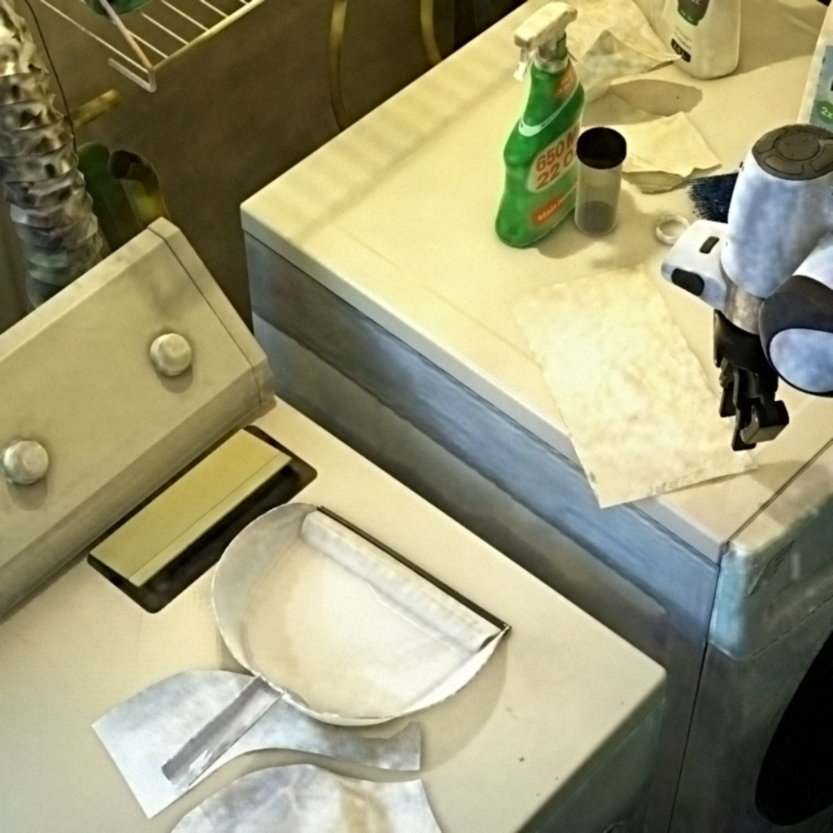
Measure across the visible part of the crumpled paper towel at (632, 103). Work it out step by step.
Physical span: about 17.6 cm
Edge pixels: (606, 30), (664, 189)
Apparent span = sqrt((664 - 606)^2 + (189 - 30)^2) = 169 px
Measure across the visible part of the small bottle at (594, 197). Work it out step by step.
Physical span: about 4.3 cm
Edge pixels: (576, 196), (619, 199)
Apparent span = sqrt((619 - 576)^2 + (199 - 196)^2) = 43 px
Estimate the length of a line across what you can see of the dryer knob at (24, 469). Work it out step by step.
Physical span: about 4.5 cm
Edge pixels: (24, 438), (24, 487)
Apparent span = 487 - 438 = 49 px
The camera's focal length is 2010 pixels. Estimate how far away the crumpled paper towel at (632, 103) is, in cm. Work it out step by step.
Distance = focal length * physical span / apparent span = 2010 * 17.6 / 169 = 209.3 cm
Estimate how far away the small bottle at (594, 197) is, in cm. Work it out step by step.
Distance = focal length * physical span / apparent span = 2010 * 4.3 / 43 = 201.0 cm
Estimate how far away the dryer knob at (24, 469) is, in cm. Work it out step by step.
Distance = focal length * physical span / apparent span = 2010 * 4.5 / 49 = 184.6 cm
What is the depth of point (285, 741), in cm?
178.0
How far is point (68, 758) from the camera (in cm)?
177.9
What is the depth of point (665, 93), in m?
2.201
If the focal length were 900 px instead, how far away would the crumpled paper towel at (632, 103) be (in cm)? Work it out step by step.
Distance = focal length * physical span / apparent span = 900 * 17.6 / 169 = 93.7 cm
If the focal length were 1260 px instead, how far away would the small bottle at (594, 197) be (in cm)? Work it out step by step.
Distance = focal length * physical span / apparent span = 1260 * 4.3 / 43 = 126.0 cm
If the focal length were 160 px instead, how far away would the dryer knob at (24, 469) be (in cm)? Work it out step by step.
Distance = focal length * physical span / apparent span = 160 * 4.5 / 49 = 14.7 cm
